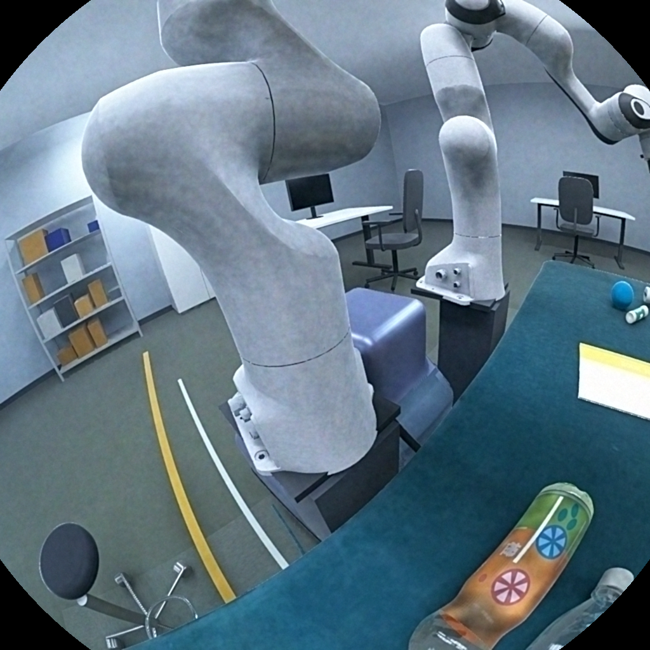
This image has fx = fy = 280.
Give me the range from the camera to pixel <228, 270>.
7.0 inches
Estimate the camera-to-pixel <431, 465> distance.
10.0 inches
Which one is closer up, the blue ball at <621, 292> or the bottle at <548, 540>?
the bottle
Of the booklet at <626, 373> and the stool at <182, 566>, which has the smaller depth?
the booklet
